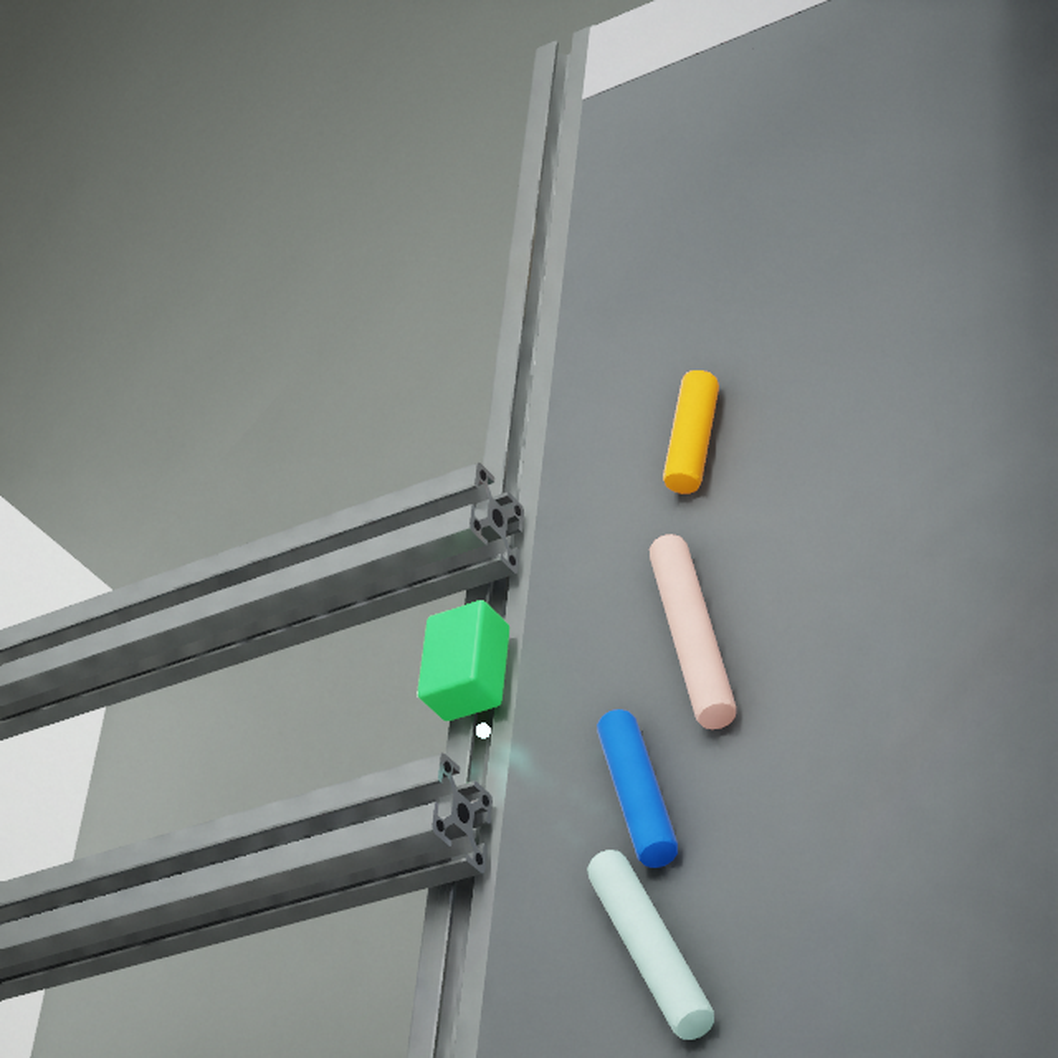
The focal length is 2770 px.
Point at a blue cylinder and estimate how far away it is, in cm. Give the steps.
Pixel: (620, 749)
Endpoints: (617, 795), (657, 781)
Apparent span = sqrt((657 - 617)^2 + (795 - 781)^2) = 42 px
Actual span: about 1.3 cm
Distance from the camera = focal length * actual span / apparent span = 2770 * 1.3 / 42 = 85.7 cm
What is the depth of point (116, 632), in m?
1.02
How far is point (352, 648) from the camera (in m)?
2.21
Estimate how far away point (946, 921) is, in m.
0.77
